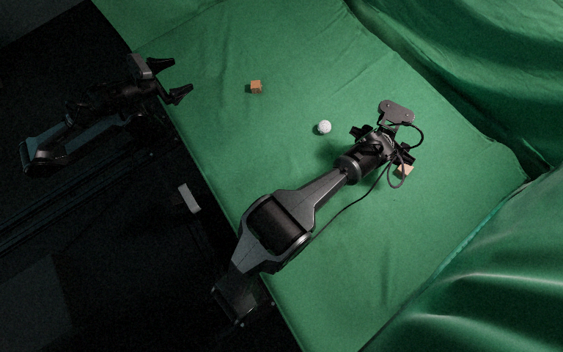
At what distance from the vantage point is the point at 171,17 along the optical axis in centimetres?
106.8

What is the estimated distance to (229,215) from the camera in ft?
2.72

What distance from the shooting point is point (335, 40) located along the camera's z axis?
960 millimetres

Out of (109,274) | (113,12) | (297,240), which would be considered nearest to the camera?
(297,240)

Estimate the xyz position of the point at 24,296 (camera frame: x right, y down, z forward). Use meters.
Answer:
(-0.723, 0.339, 0.805)

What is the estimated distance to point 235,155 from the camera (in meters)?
0.88

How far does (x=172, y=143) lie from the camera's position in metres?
0.94

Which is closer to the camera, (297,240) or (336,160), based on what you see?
(297,240)

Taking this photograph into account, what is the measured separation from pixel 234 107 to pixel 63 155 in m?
0.50

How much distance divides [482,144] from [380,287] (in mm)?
471

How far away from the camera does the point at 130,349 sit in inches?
30.93

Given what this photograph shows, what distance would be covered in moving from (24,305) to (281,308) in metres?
0.72

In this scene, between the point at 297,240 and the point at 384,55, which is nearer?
the point at 297,240

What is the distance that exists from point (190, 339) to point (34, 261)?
0.64 metres

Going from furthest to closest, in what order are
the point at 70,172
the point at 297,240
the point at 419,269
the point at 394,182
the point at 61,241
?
the point at 70,172 > the point at 61,241 > the point at 394,182 > the point at 419,269 > the point at 297,240

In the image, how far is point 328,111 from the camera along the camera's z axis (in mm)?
881

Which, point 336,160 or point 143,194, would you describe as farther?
point 143,194

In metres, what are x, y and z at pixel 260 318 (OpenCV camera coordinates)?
(-0.103, 0.703, 1.410)

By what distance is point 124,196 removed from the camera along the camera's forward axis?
3.089ft

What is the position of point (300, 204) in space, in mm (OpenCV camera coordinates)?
(28, 42, 430)

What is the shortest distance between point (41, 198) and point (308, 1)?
114.7 centimetres

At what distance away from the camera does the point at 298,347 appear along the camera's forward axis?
4.416 ft

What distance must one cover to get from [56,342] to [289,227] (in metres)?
0.81
